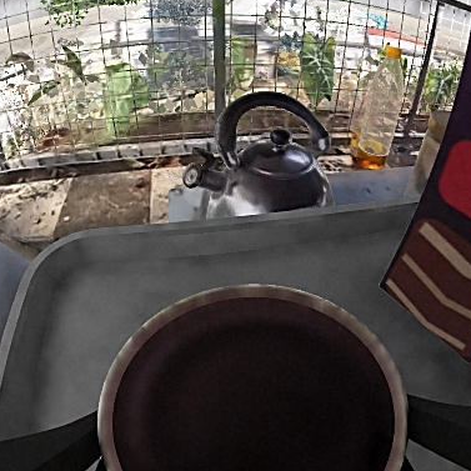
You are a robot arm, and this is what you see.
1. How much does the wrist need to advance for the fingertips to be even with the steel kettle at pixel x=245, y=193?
28.8 cm
